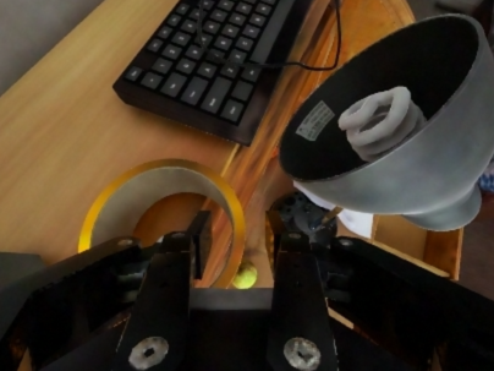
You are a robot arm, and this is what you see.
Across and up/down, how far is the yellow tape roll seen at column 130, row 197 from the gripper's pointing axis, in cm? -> It's 7.1 cm left and 1.5 cm up in the gripper's frame.
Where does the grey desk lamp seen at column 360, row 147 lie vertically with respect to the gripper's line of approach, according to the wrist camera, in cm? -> Approximately 4.7 cm up.
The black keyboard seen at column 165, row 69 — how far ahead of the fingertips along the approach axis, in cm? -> 8.3 cm along the approach axis.
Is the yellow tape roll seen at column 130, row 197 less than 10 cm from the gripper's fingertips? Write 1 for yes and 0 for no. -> 1
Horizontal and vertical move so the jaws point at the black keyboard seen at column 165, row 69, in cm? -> You'd go 6.7 cm left and 11.5 cm up.
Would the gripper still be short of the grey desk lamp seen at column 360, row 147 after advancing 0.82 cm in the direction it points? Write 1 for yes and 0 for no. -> 1
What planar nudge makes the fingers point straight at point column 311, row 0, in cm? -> Slide 8.1 cm right and 21.2 cm up.
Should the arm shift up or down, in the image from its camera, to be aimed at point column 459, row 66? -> Direction: up.
